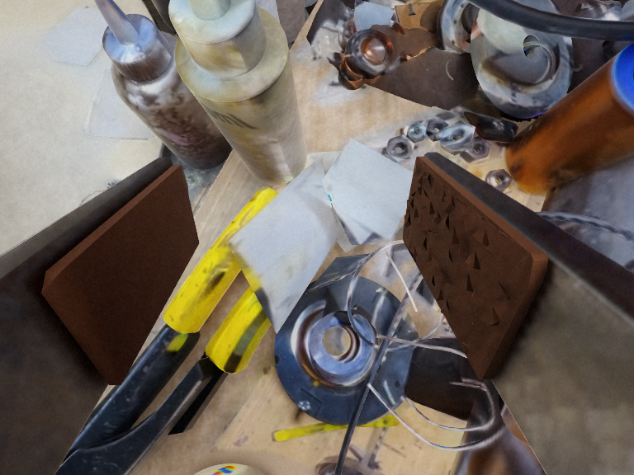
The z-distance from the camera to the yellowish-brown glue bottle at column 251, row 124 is 13.2 cm.
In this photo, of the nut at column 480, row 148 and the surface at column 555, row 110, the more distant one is the nut at column 480, row 148.
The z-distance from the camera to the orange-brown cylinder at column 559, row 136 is 17.4 cm.
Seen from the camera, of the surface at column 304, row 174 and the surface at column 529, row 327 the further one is the surface at column 304, row 174.
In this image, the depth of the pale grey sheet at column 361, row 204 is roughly 19.9 cm.
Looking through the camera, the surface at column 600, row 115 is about 14.9 cm away.
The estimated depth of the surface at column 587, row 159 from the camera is 17.0 cm.
